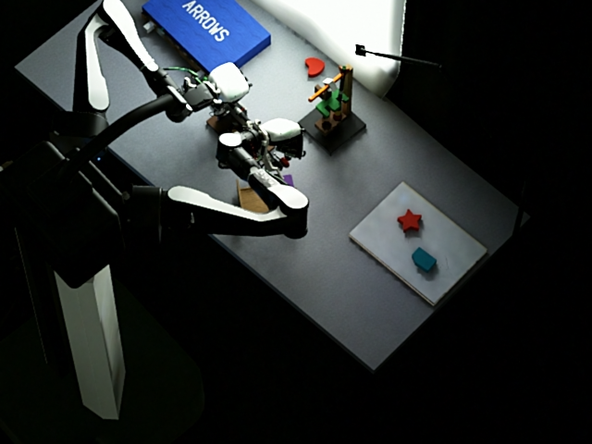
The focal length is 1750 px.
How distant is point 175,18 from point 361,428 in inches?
48.36

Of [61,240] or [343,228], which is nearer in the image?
[61,240]

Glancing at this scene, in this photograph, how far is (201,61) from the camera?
4661mm

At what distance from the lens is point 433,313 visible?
4.392m

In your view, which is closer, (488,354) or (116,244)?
(116,244)

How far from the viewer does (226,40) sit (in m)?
4.690

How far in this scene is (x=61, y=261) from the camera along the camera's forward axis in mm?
3919

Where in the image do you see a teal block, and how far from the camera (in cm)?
[419, 260], 441.6 cm

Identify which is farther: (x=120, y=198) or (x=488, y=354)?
(x=488, y=354)

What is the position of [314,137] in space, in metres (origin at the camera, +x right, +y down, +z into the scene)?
(0.050, -0.223, 4.594)

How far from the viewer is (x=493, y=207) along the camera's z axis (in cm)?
451.7

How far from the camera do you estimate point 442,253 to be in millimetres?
4444

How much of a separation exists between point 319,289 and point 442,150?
516mm

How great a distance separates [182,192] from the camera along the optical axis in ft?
13.218

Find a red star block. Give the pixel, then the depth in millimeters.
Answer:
[409, 223], 4464 millimeters

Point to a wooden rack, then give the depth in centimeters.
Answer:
(326, 107), 449.9 centimeters

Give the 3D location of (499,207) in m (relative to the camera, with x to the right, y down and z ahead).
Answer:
(0.525, -0.037, 4.516)

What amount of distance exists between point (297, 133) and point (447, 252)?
0.499m

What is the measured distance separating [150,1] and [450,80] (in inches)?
41.69

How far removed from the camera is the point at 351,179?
4.556 m
